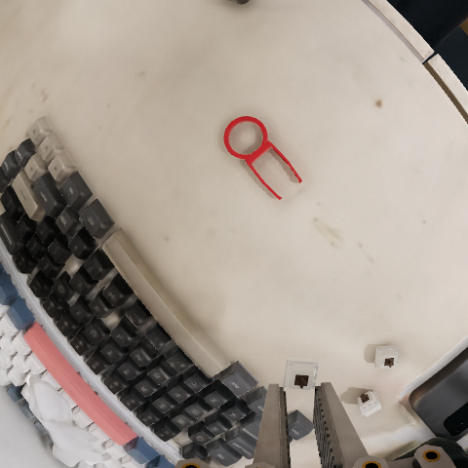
**Would the hand remain short of the dark gray phone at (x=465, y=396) following a 2 cm forward move along its axis? (yes/no)**
yes

**Determine the left-right offset of the beige space bar keycap at (x=195, y=345) from the fingertips. I need it in centimetres.**
left: 6.3 cm

**Is the dark gray phone on the gripper's right or left side?**
right

**In the direction the fingers point, how far is the beige space bar keycap at (x=195, y=345) ahead of the jaws? I need it in centimetres.**
6.0 cm

**you need to point at the dark gray phone - up or down in your camera picture?**
down

